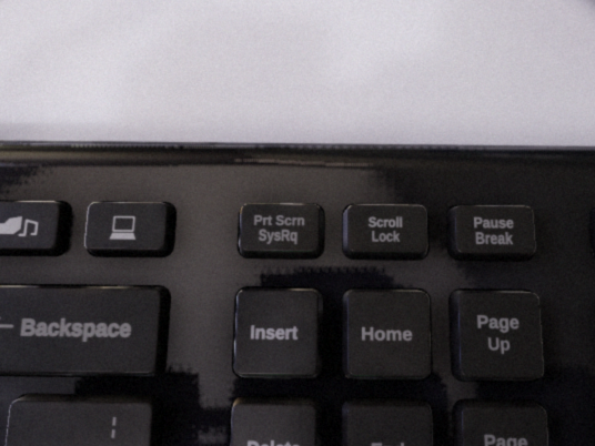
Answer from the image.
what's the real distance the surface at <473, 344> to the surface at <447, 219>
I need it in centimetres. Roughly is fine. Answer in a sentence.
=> It's about 2 centimeters.
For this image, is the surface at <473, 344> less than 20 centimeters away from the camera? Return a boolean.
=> True
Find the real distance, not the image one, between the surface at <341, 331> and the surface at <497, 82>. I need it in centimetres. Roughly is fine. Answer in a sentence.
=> It's about 8 centimeters.
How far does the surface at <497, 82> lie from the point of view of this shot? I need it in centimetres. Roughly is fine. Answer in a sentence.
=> It's about 13 centimeters away.
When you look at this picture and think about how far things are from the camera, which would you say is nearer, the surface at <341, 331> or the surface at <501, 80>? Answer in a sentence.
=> The surface at <341, 331> is closer.
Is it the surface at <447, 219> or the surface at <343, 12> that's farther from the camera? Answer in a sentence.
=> The surface at <343, 12> lies farther out.
